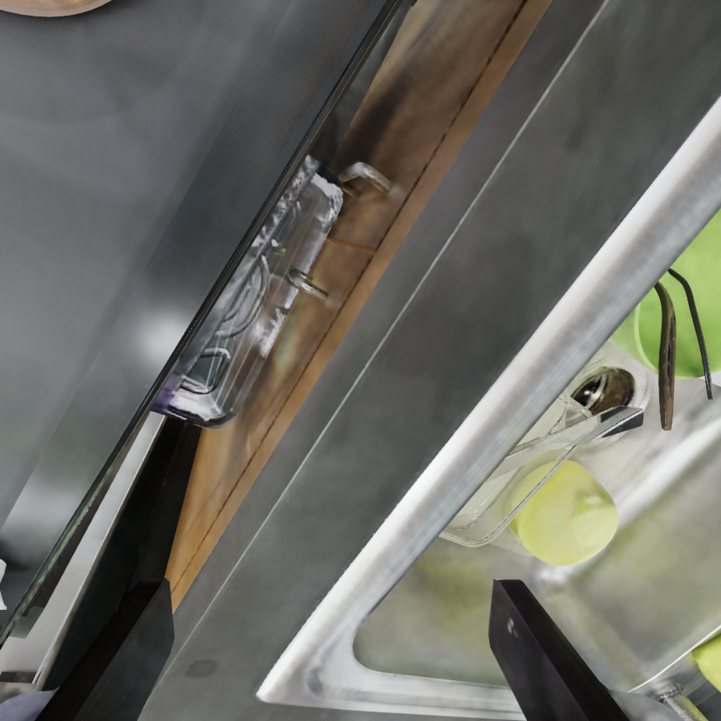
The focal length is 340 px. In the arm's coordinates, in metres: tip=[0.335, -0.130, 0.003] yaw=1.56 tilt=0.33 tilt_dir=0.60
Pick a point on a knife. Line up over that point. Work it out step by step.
Knife: at (610, 417)
Spot straight below the gripper: (308, 465)
Error right in the image ≈ 0.283 m
Error up in the image ≈ -0.065 m, after correcting for the viewing angle (in raw pixels, the point is above the landing spot)
Image right, in the arm's axes = (cos(yaw), sin(yaw)) = (cos(1.56), sin(1.56)) = (0.011, 1.000)
Image up, in the arm's axes = (-sin(yaw), cos(yaw)) = (-1.000, 0.011)
Move = error right × image right + error up × image up = 0.283 × (0.011, 1.000) + (-0.065) × (-1.000, 0.011) = (0.068, 0.282) m
Target = tip + move = (0.335, -0.130) + (0.068, 0.282) = (0.403, 0.152) m
Distance to move = √(0.068² + 0.282²) = 0.290 m
Lined up to begin with (within 0.02 m)? 0.290 ≥ 0.02, so no
